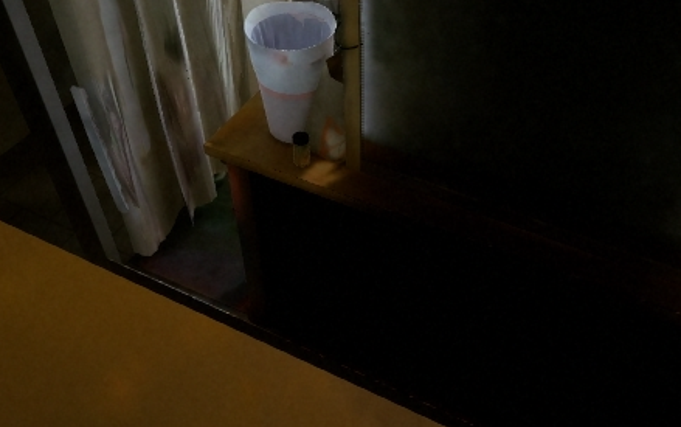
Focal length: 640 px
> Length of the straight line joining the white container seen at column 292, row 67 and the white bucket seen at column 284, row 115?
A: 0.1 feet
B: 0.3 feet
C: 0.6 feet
C
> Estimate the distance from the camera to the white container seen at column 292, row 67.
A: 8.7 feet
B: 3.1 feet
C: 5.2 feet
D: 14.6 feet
C
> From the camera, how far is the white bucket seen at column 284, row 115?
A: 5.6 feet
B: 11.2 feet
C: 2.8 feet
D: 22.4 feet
A
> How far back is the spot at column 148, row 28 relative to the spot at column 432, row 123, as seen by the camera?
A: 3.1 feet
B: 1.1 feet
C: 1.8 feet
C
